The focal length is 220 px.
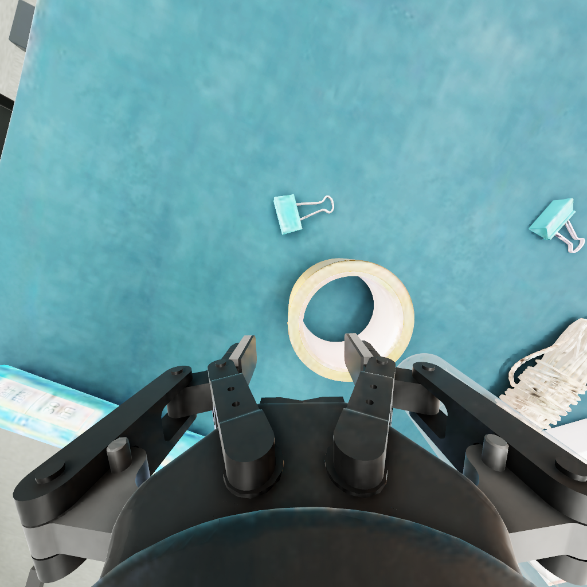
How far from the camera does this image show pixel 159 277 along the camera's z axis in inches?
8.81

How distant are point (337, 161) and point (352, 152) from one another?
0.051 feet

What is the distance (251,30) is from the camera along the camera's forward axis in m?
0.187

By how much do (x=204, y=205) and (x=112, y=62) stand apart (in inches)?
5.37

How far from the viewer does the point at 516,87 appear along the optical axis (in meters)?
0.196

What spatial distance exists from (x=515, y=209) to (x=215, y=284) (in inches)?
11.90

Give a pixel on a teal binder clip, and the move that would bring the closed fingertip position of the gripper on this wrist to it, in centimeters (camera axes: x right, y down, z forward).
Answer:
[291, 220], offset (-0.6, -10.5, 5.5)

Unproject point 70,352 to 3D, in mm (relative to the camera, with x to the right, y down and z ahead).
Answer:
(-239, 63, 237)

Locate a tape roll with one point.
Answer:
(382, 331)

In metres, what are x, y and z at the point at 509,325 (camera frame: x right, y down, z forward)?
(0.229, 0.034, 0.235)

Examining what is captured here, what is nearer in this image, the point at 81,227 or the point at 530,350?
the point at 81,227

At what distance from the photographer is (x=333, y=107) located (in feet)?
0.649

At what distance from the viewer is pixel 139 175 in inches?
8.14

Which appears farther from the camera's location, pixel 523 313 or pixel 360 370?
pixel 523 313

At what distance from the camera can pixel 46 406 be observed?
0.684 ft

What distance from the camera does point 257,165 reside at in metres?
0.206

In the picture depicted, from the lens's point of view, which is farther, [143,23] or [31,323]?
[31,323]

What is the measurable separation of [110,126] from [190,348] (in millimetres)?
219

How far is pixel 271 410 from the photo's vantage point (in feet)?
0.250
